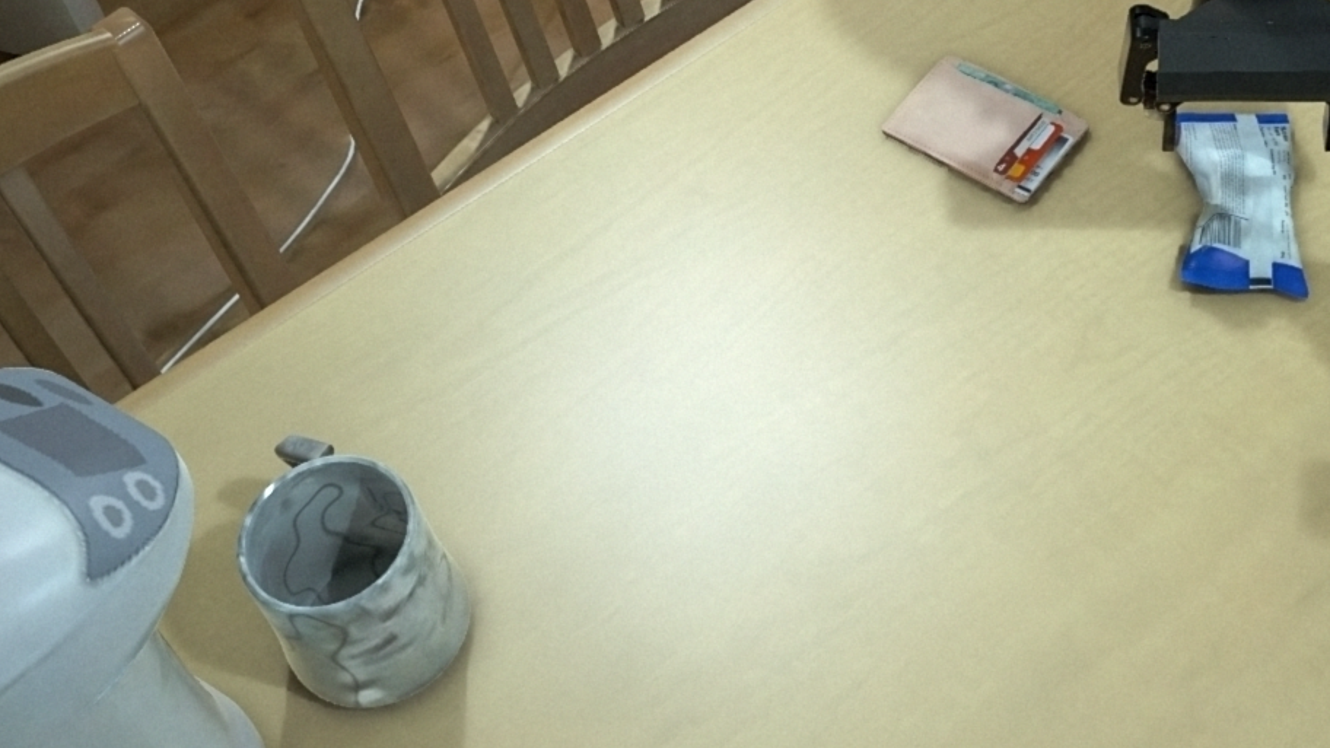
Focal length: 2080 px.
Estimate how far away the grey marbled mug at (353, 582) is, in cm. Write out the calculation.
Real size ≈ 13.6 cm
Edges: (284, 472), (420, 689)
Size in the image = √((420 - 284)² + (689 - 472)²) = 256 px
Distance = focal length · real size / size in the image = 2080 · 13.6 / 256 = 110.5 cm
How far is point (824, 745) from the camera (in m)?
1.070
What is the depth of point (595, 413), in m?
1.217
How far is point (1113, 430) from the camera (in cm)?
117.6
